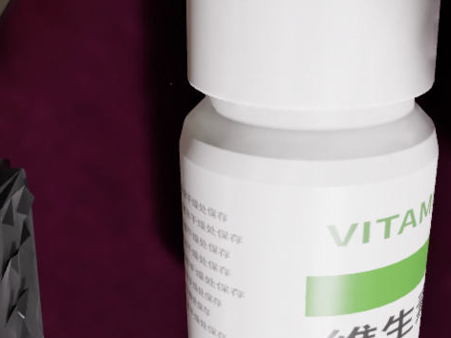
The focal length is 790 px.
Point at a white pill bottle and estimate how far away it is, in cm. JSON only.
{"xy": [289, 282], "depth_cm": 9.5}
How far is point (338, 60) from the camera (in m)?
0.084
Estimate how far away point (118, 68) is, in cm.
12.4
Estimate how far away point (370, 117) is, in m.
0.091
